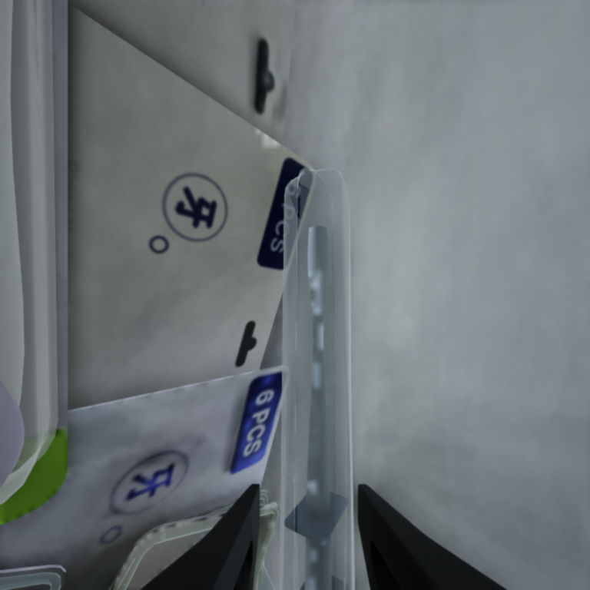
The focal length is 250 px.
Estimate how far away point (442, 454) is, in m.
0.083
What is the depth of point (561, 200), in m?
0.068
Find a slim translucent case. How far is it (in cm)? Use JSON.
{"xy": [328, 422], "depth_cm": 8.5}
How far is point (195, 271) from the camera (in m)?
0.097
